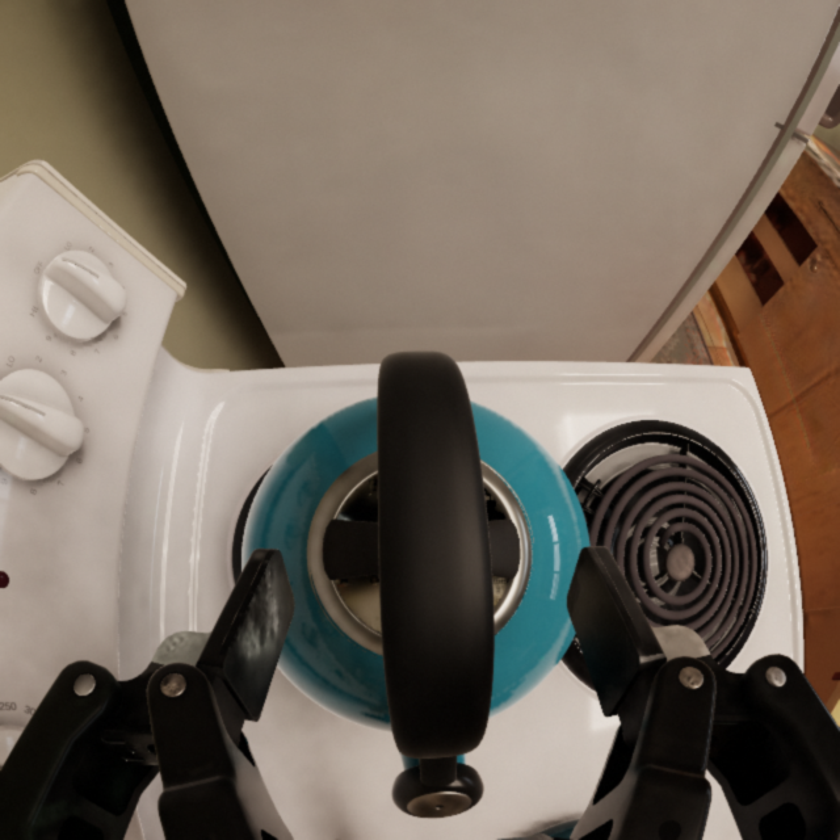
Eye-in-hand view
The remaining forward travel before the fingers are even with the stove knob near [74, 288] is 2.8 inches.
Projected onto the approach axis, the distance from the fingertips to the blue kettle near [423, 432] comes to 0.5 inches.
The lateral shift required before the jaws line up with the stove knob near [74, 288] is 6.6 inches to the left.
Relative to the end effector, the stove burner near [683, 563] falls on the right.
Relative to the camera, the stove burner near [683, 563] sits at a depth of 10.6 inches.
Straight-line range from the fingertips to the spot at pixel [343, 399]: 9.6 inches.
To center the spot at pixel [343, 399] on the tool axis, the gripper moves 2.6 inches to the left and 1.3 inches down.
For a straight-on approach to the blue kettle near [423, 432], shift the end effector 0.1 inches to the left and 1.2 inches up.
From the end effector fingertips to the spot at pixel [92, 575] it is 6.7 inches.
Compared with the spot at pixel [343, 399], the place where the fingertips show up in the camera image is lower.
